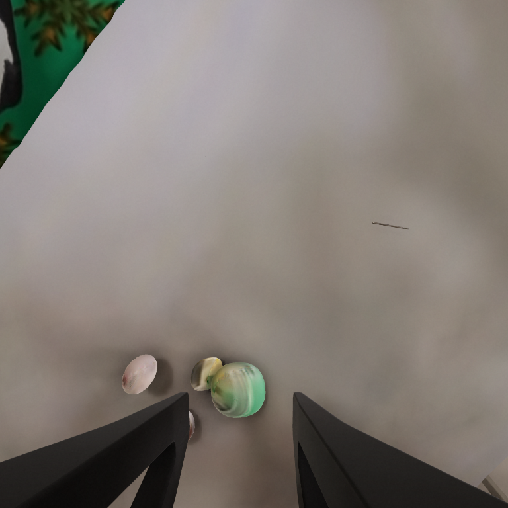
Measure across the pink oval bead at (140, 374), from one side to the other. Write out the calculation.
Actual size ≈ 1.3 cm
Edges: (129, 363), (150, 384)
Size in the image = √((150 − 129)² + (384 − 363)²) = 30 px
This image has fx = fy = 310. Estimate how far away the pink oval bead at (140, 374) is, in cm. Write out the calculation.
Distance from the camera = focal length × actual size ÷ size in the image = 310 × 1.3 ÷ 30 = 13.4 cm
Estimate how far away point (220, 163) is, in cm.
13.7
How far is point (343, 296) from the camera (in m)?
0.139
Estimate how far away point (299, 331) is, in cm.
14.4
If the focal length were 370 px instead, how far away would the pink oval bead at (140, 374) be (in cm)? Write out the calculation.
Distance from the camera = focal length × actual size ÷ size in the image = 370 × 1.3 ÷ 30 = 16.0 cm
